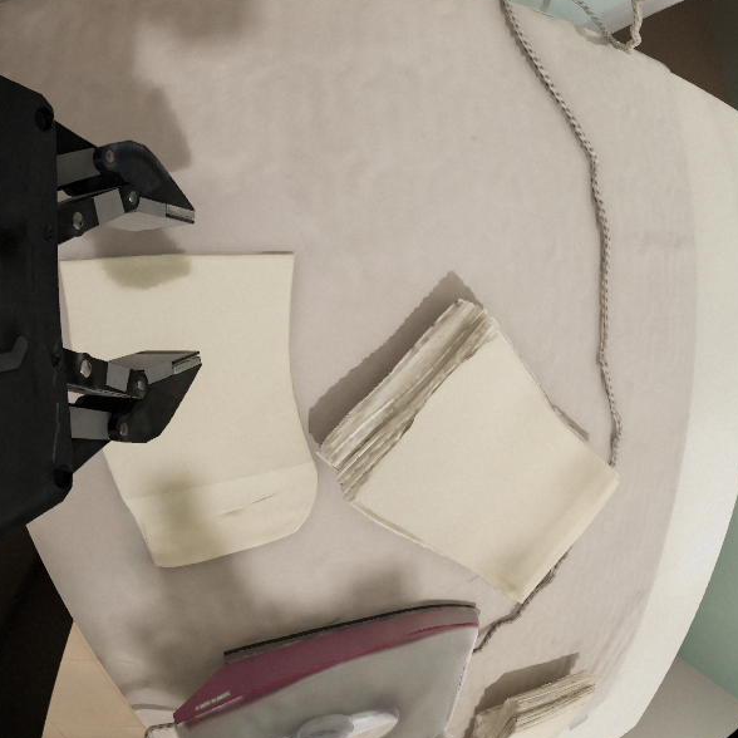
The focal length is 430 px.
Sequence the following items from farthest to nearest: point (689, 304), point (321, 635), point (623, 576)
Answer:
point (623, 576), point (689, 304), point (321, 635)

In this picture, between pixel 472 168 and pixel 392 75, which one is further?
pixel 472 168

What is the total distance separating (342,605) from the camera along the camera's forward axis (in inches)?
10.93

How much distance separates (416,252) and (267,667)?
289 millimetres

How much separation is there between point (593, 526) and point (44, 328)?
1.395 ft

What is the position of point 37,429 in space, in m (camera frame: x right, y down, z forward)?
(-0.061, 0.013, 0.063)

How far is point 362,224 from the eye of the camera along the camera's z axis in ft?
0.751

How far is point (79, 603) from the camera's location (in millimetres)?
217

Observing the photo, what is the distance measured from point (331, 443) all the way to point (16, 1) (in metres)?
0.335

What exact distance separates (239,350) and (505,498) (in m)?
0.186

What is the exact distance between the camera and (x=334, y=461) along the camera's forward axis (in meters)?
0.215

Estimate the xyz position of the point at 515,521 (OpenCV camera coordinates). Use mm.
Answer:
(100, 106, 274)

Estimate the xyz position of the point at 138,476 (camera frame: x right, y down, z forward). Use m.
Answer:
(-0.128, 0.062, 0.213)

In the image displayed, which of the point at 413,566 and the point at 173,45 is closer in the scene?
the point at 173,45

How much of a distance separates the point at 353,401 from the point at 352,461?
46 millimetres

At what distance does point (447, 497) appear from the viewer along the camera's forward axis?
0.788 ft

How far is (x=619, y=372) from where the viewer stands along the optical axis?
321 mm

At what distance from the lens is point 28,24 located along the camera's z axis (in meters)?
0.136

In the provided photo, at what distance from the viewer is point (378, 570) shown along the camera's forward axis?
0.280 meters

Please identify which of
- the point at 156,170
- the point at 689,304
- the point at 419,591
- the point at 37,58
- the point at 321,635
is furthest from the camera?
the point at 689,304

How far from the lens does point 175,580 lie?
0.235 m

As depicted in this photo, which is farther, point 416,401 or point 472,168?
point 472,168
